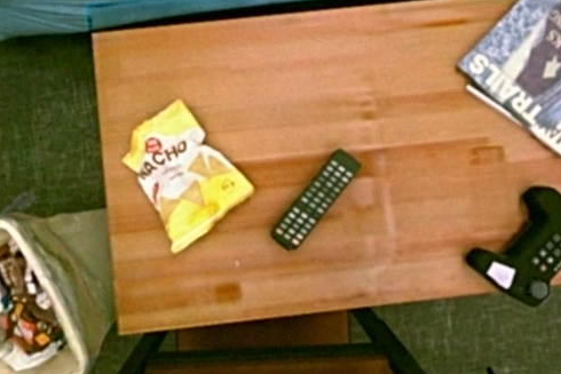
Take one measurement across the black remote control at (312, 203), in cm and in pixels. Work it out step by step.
True size: about 16.3 cm
Opposite edges: (279, 244), (351, 155)
Size in the image = sqrt((351 - 279)^2 + (244 - 155)^2) = 114 px
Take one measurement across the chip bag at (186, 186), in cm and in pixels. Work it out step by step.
True size: about 16.7 cm
Opposite edges: (137, 126), (215, 221)
Size in the image = sqrt((215 - 137)^2 + (221 - 126)^2) = 123 px
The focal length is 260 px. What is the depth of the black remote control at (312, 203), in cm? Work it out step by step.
Distance = focal length * true size / size in the image = 260 * 16.3 / 114 = 37.2 cm
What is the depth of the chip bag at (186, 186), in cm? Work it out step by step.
Distance = focal length * true size / size in the image = 260 * 16.7 / 123 = 35.3 cm
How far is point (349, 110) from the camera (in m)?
0.40
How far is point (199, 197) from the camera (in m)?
0.37
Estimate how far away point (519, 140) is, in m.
0.40
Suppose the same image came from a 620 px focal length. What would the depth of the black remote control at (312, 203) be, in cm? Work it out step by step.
Distance = focal length * true size / size in the image = 620 * 16.3 / 114 = 88.6 cm
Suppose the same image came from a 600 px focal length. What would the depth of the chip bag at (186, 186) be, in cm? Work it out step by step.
Distance = focal length * true size / size in the image = 600 * 16.7 / 123 = 81.5 cm
